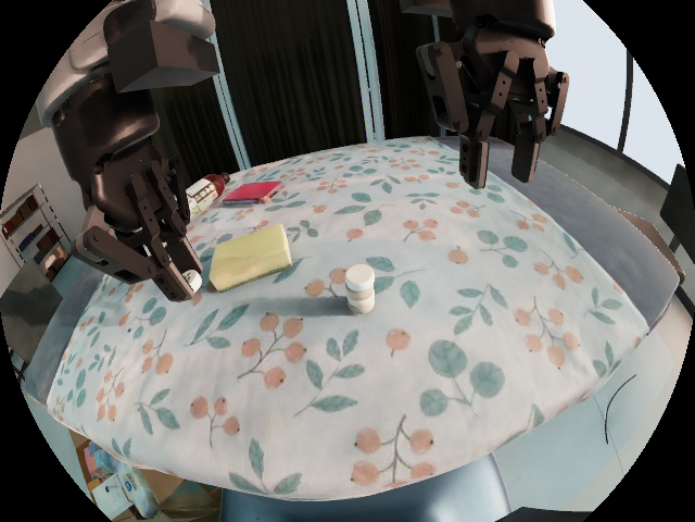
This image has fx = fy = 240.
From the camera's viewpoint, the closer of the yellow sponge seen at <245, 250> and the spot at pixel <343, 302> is the spot at pixel <343, 302>.
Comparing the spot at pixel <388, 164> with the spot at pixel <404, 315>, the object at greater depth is the spot at pixel <388, 164>.
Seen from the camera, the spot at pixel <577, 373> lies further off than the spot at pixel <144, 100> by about 3.9 centimetres.
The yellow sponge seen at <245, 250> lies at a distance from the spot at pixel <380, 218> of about 18.6 centimetres.
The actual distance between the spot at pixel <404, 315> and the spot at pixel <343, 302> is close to 6.0 centimetres.
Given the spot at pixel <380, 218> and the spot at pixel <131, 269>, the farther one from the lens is the spot at pixel <380, 218>.
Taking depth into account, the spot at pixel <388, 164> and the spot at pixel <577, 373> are 49.2 centimetres apart.
